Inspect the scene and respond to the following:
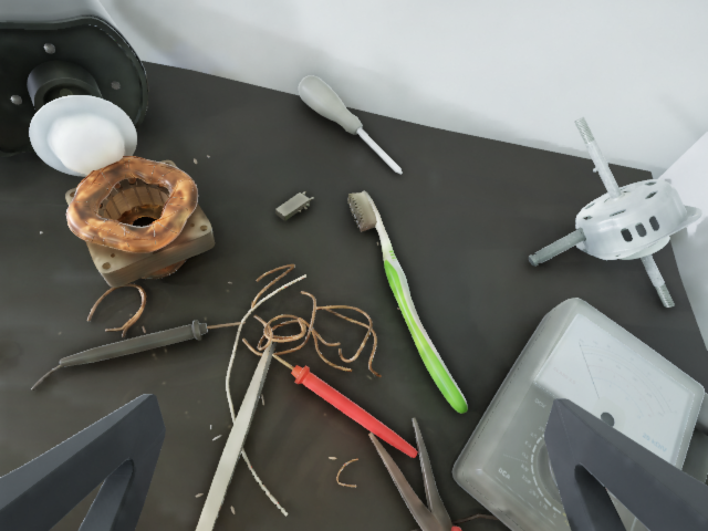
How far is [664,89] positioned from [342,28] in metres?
0.305

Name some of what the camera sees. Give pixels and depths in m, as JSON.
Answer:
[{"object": "steel tweezers", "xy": [208, 510], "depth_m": 0.235}, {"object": "dark grey test probe", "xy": [95, 352], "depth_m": 0.264}, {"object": "copper stator", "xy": [177, 205], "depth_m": 0.280}, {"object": "red test probe", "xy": [309, 383], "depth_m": 0.274}, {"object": "white domed disc", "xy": [62, 138], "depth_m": 0.261}, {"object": "silver motor", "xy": [630, 221], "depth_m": 0.312}]

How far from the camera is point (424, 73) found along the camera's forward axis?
16.02 inches

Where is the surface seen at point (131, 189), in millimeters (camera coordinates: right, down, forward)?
(-161, -55, 300)

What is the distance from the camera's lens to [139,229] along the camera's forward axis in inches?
10.48

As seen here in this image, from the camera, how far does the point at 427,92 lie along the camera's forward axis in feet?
1.391

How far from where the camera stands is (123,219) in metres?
0.317

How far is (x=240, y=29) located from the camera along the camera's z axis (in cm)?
39.3

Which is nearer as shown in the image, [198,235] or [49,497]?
[49,497]

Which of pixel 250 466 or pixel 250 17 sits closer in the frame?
pixel 250 466

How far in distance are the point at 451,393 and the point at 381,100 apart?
307mm

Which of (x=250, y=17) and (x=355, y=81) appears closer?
(x=250, y=17)

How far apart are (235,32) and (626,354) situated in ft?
1.399

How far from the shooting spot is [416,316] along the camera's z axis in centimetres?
30.8

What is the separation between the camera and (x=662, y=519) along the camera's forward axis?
6.8cm

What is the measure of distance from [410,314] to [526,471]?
122 mm

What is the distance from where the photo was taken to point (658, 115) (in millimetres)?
412

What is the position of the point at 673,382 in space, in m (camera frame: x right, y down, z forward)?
(0.212, 0.078, 0.277)
